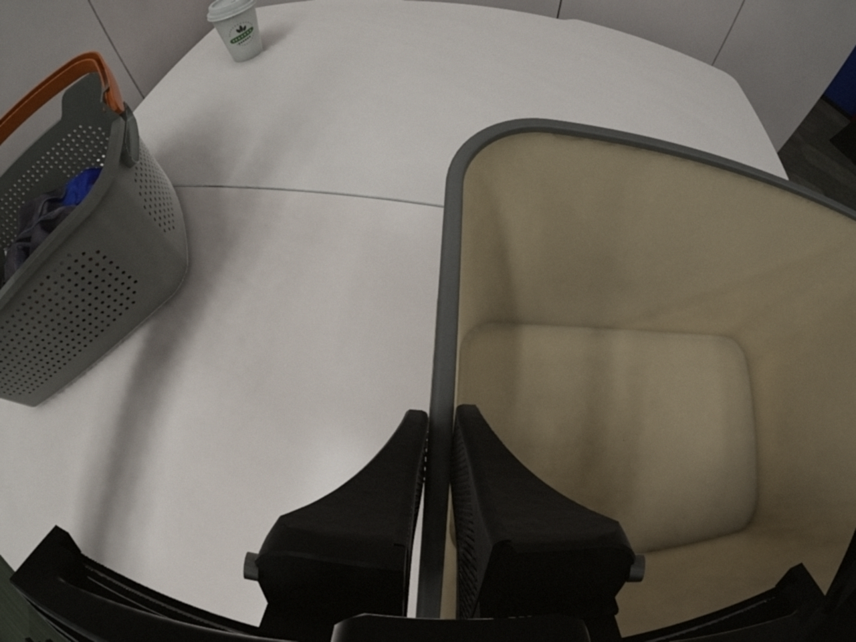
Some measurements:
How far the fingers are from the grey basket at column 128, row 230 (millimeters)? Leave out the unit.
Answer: 329
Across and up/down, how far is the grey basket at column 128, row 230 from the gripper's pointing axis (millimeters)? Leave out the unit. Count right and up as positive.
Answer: [-276, 61]
